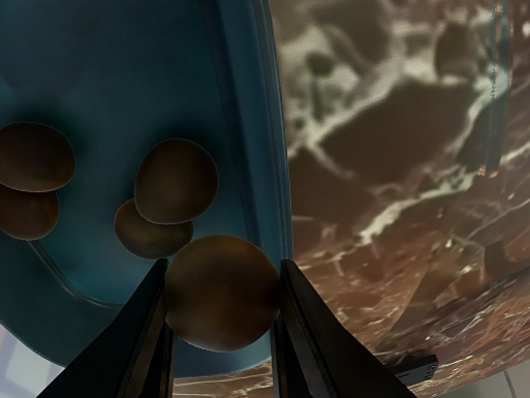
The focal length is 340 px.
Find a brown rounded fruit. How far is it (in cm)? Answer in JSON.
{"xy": [210, 303], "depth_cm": 8.4}
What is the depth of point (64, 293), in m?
0.222
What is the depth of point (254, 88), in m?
0.092
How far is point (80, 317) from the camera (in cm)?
22.8
